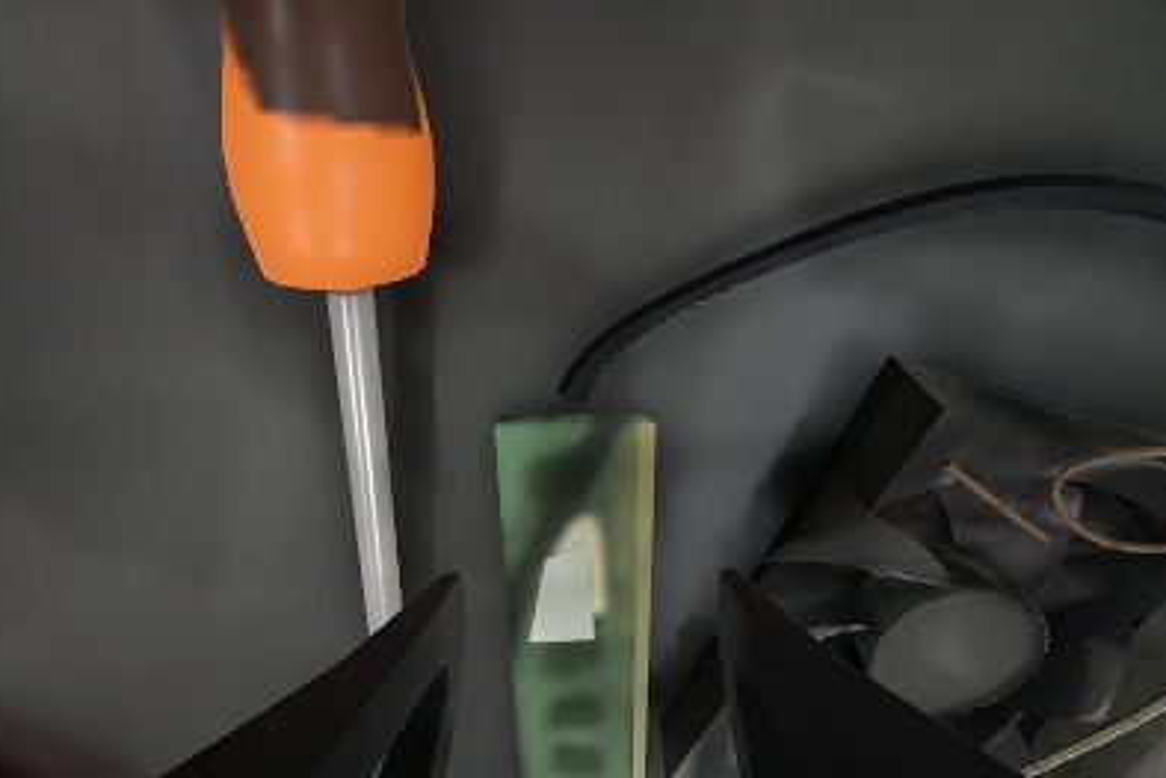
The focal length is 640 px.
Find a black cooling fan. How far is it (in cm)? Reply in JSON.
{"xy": [981, 507], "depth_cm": 11.7}
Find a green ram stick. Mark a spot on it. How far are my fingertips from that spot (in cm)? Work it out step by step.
Where the fingertips would meet: at (591, 598), depth: about 11.5 cm
Green ram stick: at (593, 732), depth: about 14.9 cm
Forward = object depth - fingertip depth = 14.9 - 11.5 = 3.4 cm
Right of the fingertips: about 0.0 cm
Down from the fingertips: about 4.4 cm
Distance = sqrt(forward^2 + right^2 + down^2) = sqrt(3.4^2 + 0.0^2 + 4.4^2) = 5.6 cm
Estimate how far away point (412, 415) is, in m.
0.123
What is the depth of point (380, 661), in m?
0.079
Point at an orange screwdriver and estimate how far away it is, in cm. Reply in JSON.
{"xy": [341, 137], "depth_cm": 7.9}
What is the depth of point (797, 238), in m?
0.103
